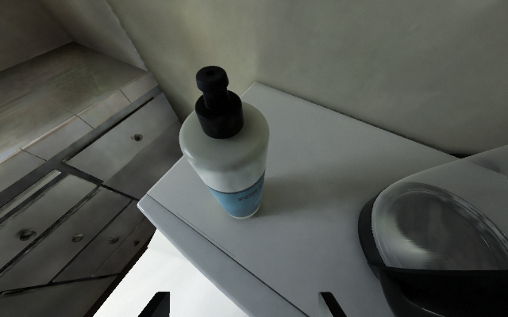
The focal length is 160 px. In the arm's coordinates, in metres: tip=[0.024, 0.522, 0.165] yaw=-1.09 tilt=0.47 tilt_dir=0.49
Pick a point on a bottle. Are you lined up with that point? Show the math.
Bottle: at (244, 181)
Spot straight below the gripper: (250, 270)
Error right in the image ≈ -0.002 m
Error up in the image ≈ 0.066 m
Image right, in the arm's axes = (cos(yaw), sin(yaw)) = (cos(-1.09), sin(-1.09)) = (0.462, -0.887)
Image up, in the arm's axes = (-sin(yaw), cos(yaw)) = (0.887, 0.462)
Move = error right · image right + error up · image up = -0.002 · (0.462, -0.887) + 0.066 · (0.887, 0.462) = (0.058, 0.032) m
Target = tip + move = (0.024, 0.522) + (0.058, 0.032) = (0.082, 0.554) m
Length of the move = √(0.058² + 0.032²) = 0.066 m
Lined up (within 0.02 m)? 0.066 ≥ 0.02, so no
